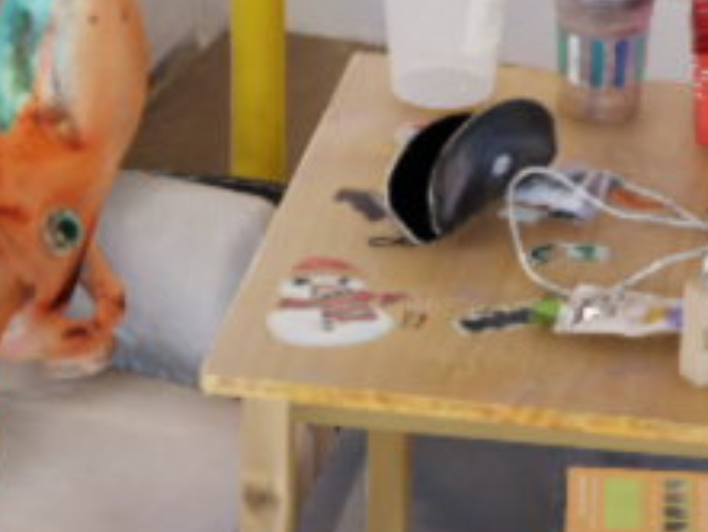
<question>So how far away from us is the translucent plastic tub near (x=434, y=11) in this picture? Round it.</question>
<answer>3.2 m.</answer>
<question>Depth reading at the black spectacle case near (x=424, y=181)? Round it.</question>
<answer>3.0 m.</answer>
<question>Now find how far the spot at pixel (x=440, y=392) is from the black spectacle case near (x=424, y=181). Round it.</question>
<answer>0.3 m.</answer>
